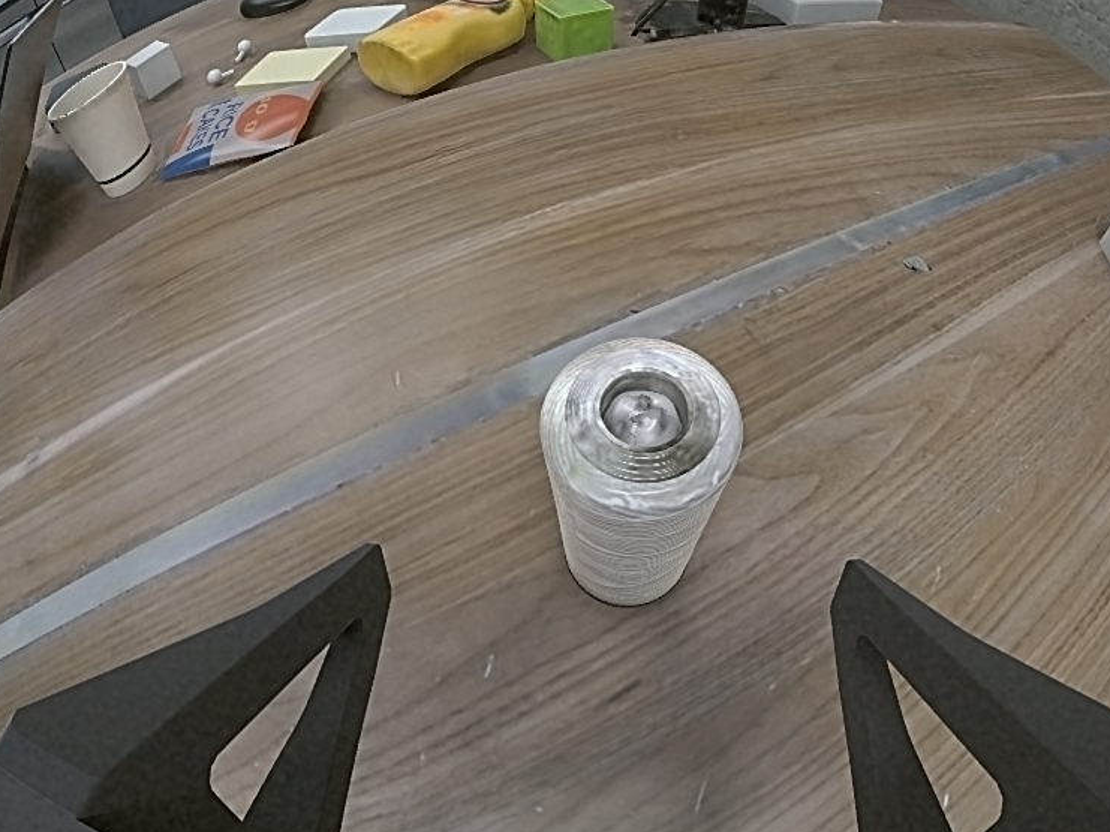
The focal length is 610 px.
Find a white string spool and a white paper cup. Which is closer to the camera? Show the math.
White string spool: at (662, 457), depth ≈ 13.3 cm
White paper cup: at (93, 128), depth ≈ 32.2 cm
Comparison: 13.3 < 32.2
Closer to the camera: white string spool
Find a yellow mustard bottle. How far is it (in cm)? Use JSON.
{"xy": [436, 53], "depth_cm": 42.2}
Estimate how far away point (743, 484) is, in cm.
24.4
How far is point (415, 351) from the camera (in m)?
0.269
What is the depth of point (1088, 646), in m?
0.208
